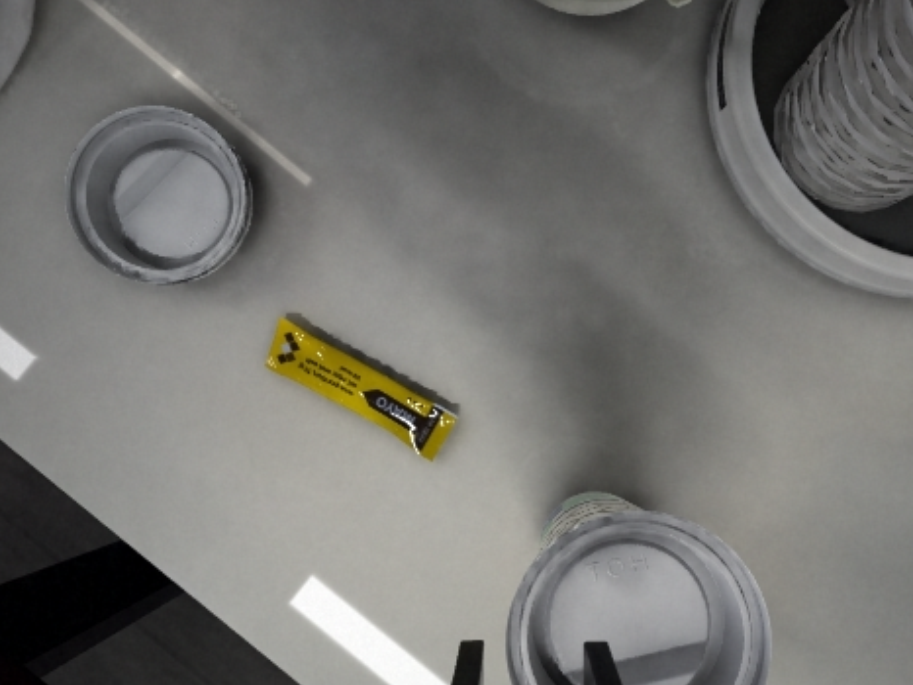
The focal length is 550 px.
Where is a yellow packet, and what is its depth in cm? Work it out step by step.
Pixel: (435, 421)
Opposite edges: (272, 340), (444, 438)
Span in the image = √((444 - 272)² + (438 - 340)²) = 198 px
Real span ≈ 11.0 cm
Depth = focal length × real span / span in the image = 550 × 11.0 / 198 = 30.6 cm
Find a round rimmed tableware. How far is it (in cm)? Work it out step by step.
Pixel: (118, 226)
Opposite edges: (64, 194), (246, 194)
Span in the image = 246 - 64 = 182 px
Real span ≈ 9.1 cm
Depth = focal length × real span / span in the image = 550 × 9.1 / 182 = 27.5 cm
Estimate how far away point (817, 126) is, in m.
0.262
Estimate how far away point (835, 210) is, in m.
0.293
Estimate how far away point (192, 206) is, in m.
0.301
